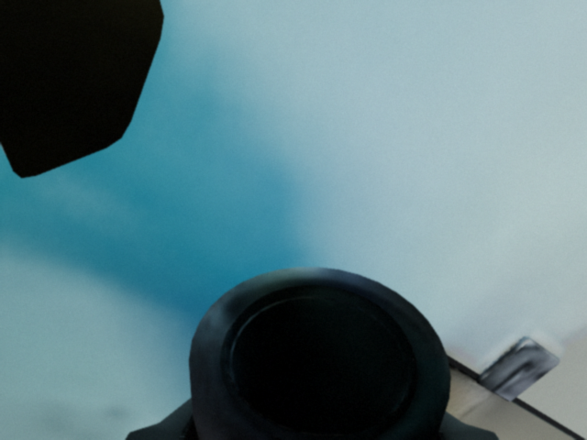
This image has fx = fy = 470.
The distance from the camera to the spot at pixel (216, 303) is 4.7 inches.
Of the pair the spot at pixel (485, 391) and the spot at pixel (282, 347), the one farther out is the spot at pixel (485, 391).
In the real scene, the spot at pixel (71, 24) and the spot at pixel (352, 335) are separated by 4.2 inches, point to point.
The distance separating the spot at pixel (282, 347) and the spot at pixel (216, 303) is roughly 1.0 inches.
The z-distance from the camera to the spot at pixel (71, 24) is 4.4 inches.
